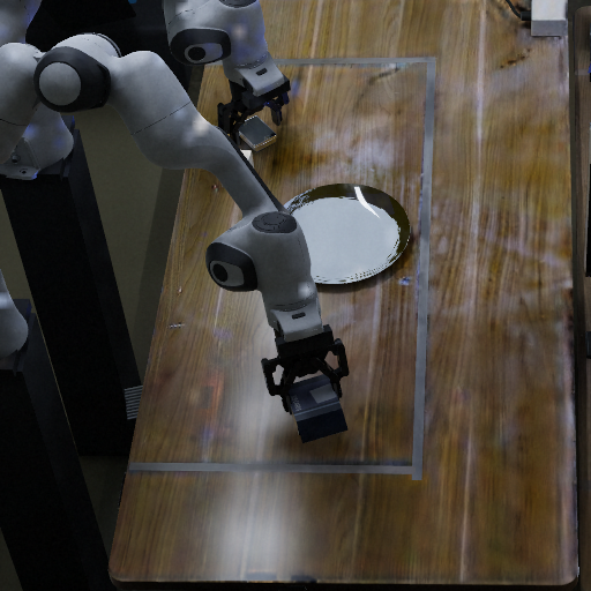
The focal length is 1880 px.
The small rectangular box at pixel x=253, y=126 sits 3.7 m from the camera.
The point at x=212, y=163 sits 3.0 m from the camera.
The depth of the point at x=405, y=446 is 3.1 m.
